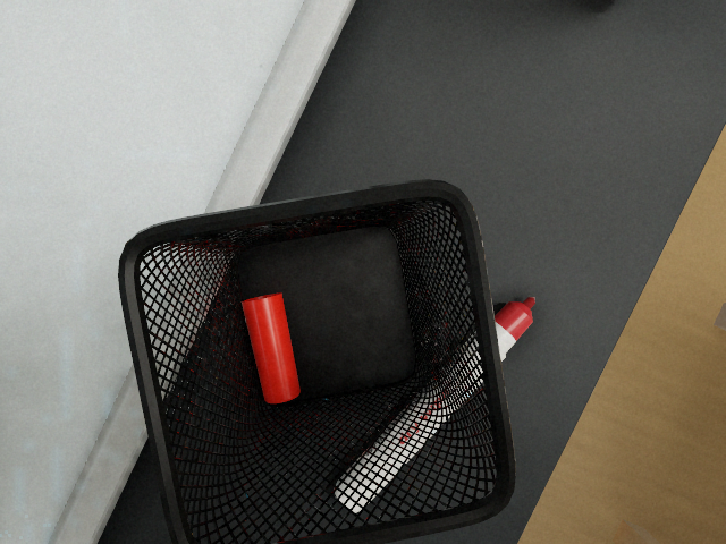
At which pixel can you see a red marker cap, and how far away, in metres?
(272, 368), 0.200 metres

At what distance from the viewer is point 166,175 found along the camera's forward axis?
0.202 m

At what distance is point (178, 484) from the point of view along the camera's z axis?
0.374ft

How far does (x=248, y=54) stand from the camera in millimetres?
201

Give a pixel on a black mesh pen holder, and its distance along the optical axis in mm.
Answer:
[340, 285], 216 mm

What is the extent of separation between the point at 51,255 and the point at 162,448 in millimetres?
130

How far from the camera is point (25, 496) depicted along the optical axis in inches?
8.12

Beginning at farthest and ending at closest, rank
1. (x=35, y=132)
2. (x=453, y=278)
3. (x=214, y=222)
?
(x=35, y=132) → (x=453, y=278) → (x=214, y=222)

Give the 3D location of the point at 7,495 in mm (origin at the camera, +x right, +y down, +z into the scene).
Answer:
(-148, 93, 206)

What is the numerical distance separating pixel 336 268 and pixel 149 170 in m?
0.086

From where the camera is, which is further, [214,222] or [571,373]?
[571,373]

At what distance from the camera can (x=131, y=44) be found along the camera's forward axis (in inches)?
7.81

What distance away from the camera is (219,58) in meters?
0.201

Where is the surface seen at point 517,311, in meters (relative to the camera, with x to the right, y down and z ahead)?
(0.066, 0.017, 0.209)

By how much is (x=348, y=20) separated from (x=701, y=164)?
0.171 meters

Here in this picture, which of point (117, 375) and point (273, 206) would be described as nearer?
point (273, 206)

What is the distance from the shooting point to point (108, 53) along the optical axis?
0.198 meters

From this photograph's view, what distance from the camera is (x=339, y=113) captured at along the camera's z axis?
8.44 inches

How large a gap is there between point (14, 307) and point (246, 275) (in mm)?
94
